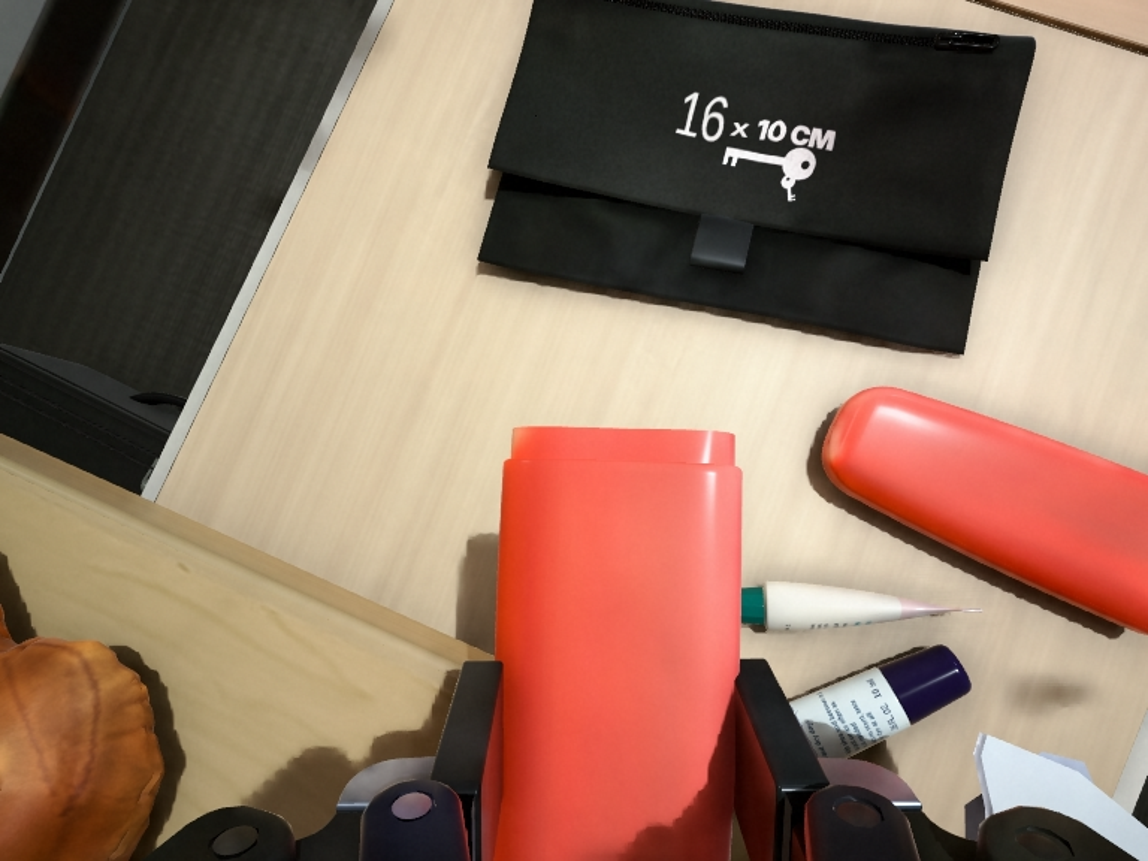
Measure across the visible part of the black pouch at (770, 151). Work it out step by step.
Actual size ≈ 16.4 cm
Edges: (505, 101), (999, 196)
Size in the image = √((999 - 505)² + (196 - 101)²) = 503 px
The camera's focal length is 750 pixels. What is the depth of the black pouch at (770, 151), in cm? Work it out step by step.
Distance = focal length · actual size / size in the image = 750 · 16.4 / 503 = 24.5 cm
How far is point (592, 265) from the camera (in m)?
0.258
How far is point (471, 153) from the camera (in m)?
0.276
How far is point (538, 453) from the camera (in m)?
0.136
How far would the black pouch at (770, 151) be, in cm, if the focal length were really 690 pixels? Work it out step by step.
Distance = focal length · actual size / size in the image = 690 · 16.4 / 503 = 22.5 cm
